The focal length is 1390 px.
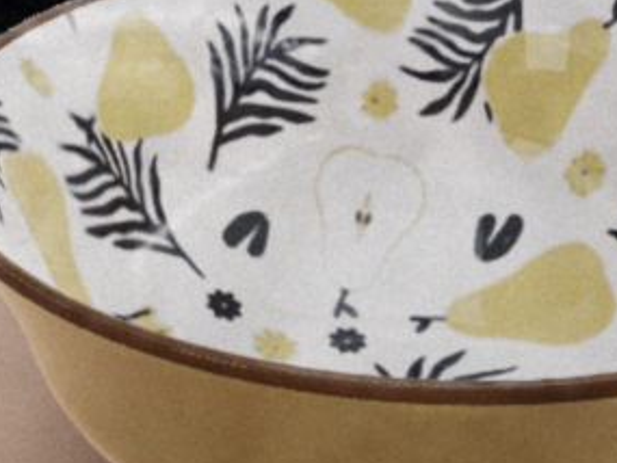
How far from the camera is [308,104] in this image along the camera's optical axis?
0.730 ft

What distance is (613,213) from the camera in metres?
0.21

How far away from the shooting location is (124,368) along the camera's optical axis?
13.4cm

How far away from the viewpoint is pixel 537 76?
0.715 feet

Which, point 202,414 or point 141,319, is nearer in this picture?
point 202,414

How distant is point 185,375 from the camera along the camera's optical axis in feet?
0.42

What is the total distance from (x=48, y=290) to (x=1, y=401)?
0.09 metres

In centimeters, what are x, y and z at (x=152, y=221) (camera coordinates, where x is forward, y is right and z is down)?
(20.8, -2.3, -0.1)

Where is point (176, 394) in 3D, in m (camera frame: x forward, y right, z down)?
(0.132, -0.013, 0.016)

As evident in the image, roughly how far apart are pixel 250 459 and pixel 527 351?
0.08 m

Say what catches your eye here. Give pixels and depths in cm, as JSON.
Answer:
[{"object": "patterned bowl", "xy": [466, 299], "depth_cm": 21.3}]

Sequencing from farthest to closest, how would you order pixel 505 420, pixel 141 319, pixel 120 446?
pixel 141 319, pixel 120 446, pixel 505 420

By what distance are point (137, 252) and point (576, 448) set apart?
0.09m

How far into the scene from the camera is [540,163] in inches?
8.65

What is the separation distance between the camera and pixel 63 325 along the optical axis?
0.438 feet

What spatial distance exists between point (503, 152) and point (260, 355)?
0.05 meters

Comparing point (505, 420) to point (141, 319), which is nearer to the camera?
point (505, 420)

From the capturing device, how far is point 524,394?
0.12 metres
